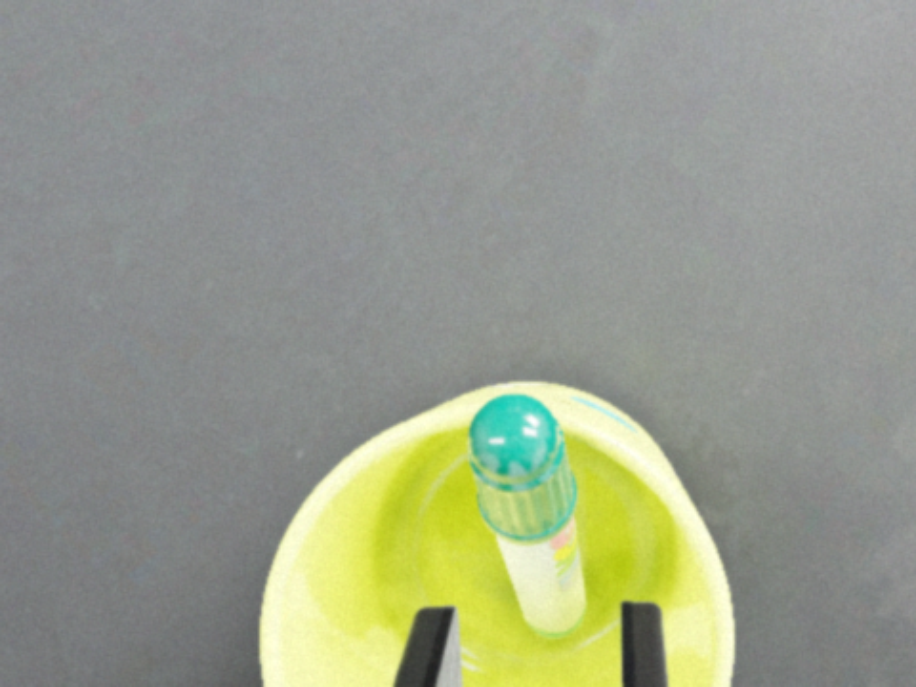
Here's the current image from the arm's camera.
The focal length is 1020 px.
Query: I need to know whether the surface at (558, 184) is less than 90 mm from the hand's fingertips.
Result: No
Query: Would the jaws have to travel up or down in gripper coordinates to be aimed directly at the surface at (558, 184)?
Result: Up
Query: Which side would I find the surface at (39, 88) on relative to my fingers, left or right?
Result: Left
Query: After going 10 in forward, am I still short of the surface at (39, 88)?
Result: No
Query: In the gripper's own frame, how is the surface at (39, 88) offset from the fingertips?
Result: 143 mm left, 72 mm up, 147 mm forward
